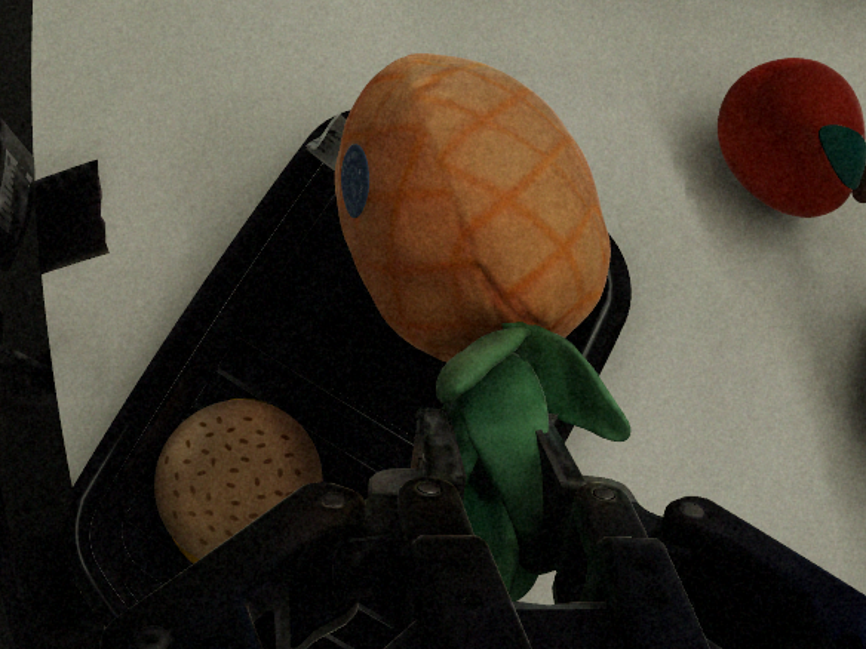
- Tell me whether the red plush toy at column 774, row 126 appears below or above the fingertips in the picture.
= above
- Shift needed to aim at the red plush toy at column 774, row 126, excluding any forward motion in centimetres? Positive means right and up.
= (15.3, 9.7)
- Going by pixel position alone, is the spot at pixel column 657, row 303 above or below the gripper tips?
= above
